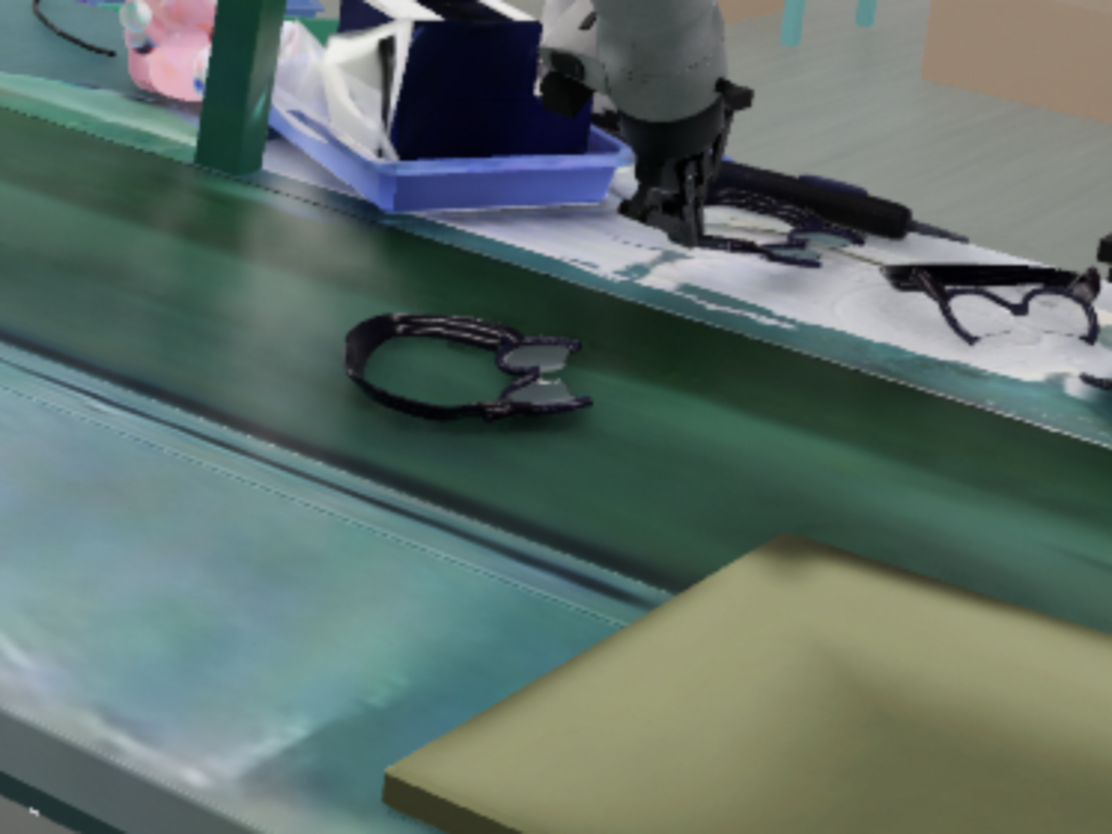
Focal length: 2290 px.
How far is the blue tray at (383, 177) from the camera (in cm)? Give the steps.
Actual size ~ 24.2 cm
Opposite edges: (316, 158), (613, 177)
Size in pixels = sqrt((613 - 316)**2 + (177 - 158)**2) = 298 px
Distance = focal length * actual size / size in pixels = 2290 * 24.2 / 298 = 186.0 cm
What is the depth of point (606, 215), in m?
1.849
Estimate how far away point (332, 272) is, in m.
1.634
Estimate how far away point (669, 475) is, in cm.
135.4
